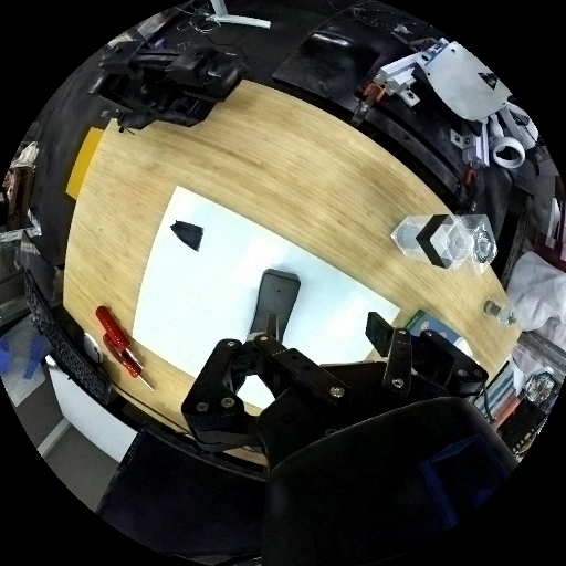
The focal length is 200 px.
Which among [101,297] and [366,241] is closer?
[366,241]

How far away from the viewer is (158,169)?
0.811 ft

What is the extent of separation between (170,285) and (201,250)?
0.081 meters

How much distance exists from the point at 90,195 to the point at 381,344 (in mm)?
520

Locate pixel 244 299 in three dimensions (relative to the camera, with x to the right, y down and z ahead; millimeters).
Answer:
(-55, 23, 293)

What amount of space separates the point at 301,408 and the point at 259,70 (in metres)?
1.483

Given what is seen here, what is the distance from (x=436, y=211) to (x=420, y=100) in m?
0.231

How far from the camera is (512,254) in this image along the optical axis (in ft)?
1.594

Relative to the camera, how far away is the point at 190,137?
23.5 cm

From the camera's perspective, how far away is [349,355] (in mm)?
315

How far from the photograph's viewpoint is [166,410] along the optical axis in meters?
0.378

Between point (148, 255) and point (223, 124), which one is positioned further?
point (148, 255)

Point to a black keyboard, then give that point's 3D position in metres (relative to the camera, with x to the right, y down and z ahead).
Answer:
(83, 368), at (-0.475, 0.204, 0.290)

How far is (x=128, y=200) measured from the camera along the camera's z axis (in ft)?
0.850

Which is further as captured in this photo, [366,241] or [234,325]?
[234,325]

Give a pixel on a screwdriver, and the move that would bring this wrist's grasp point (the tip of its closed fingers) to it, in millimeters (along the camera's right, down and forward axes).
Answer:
[126, 358], offset (-356, 126, 149)

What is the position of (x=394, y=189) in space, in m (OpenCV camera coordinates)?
(0.164, -0.138, 0.250)

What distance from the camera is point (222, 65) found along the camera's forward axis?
0.381ft

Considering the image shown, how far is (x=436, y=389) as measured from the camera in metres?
0.063
